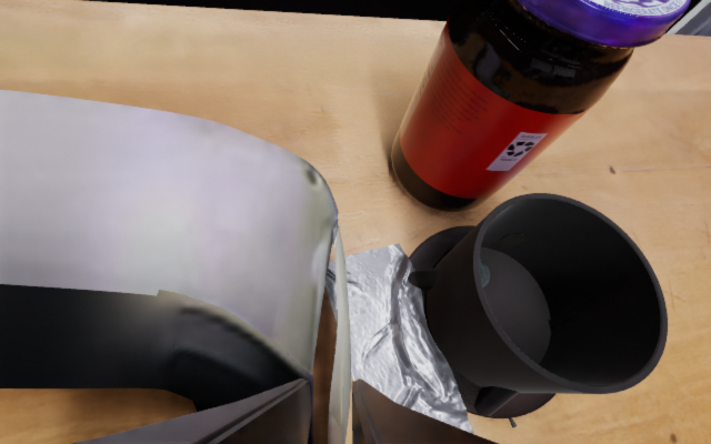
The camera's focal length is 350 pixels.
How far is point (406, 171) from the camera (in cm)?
20.1
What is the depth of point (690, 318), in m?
0.22
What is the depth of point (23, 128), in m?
0.10
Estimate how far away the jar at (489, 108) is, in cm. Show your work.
Physical size ≈ 6.5 cm
Edge pixels: (421, 78), (556, 138)
Size in the image = √((556 - 421)² + (138 - 78)²) = 148 px
Depth = focal length × physical size / size in the image = 350 × 6.5 / 148 = 15.4 cm
